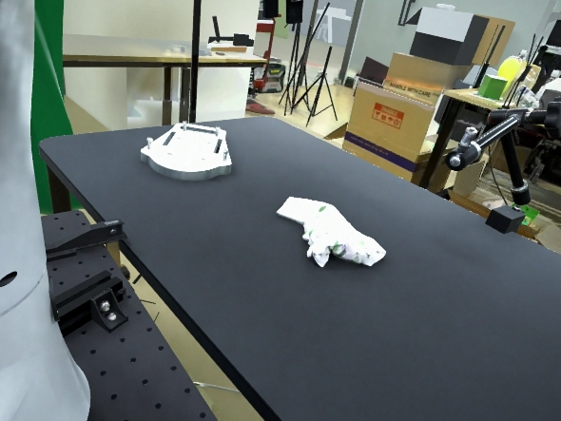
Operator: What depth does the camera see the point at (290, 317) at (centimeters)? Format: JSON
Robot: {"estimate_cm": 50.0}
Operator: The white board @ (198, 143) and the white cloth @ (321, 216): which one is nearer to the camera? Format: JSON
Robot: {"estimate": "white cloth"}
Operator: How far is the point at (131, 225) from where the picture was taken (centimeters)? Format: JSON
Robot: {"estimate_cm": 61.3}
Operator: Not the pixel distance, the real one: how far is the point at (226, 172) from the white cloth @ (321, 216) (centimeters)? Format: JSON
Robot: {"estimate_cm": 25.3}
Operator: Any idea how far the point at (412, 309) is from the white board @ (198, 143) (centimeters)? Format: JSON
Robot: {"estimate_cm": 58.9}
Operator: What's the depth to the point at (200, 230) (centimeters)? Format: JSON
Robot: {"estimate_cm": 63.4}
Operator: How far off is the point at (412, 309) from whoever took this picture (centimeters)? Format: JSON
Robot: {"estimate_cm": 55.7}
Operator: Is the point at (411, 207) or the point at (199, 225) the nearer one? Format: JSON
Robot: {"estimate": "point at (199, 225)"}
